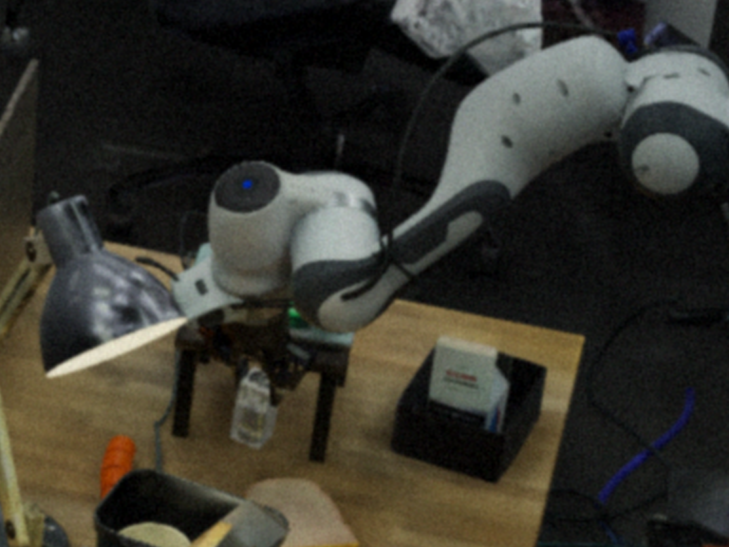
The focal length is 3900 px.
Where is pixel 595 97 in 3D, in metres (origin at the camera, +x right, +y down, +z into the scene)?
(0.235, -0.179, 3.980)

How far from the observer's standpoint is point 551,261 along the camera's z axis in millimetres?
6315

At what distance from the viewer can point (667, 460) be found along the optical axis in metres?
5.867

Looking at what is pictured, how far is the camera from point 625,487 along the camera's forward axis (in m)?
5.794

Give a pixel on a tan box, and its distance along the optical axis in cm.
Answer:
(245, 528), 403.8 cm

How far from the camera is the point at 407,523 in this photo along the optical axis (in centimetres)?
439.8

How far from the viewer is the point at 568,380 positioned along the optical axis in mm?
4689

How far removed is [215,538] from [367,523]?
39.8 cm

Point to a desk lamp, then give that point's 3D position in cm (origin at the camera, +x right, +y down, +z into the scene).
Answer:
(126,301), at (-23.7, 2.7, 387.1)

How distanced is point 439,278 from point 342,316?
216.3cm

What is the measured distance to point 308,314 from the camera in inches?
160.64

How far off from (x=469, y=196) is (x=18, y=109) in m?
0.726

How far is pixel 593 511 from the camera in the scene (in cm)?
572.9

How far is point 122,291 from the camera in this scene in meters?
3.876

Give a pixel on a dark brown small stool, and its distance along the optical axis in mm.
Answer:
(331,365), 4390 mm

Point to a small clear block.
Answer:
[255, 399]

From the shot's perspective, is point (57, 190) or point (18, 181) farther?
point (57, 190)

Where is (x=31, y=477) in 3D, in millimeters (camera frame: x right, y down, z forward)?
(-375, 230, 4382)

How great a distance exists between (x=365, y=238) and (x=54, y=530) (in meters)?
0.507

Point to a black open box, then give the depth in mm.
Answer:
(458, 443), 4473 mm

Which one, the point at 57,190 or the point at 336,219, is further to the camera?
the point at 57,190

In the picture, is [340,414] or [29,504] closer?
[29,504]
